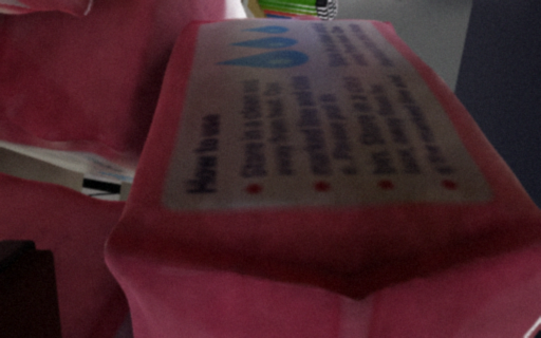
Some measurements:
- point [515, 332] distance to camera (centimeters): 9.1
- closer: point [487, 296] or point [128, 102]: point [487, 296]
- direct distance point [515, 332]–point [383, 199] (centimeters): 3.3
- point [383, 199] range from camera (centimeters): 8.8
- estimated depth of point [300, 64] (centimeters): 13.8
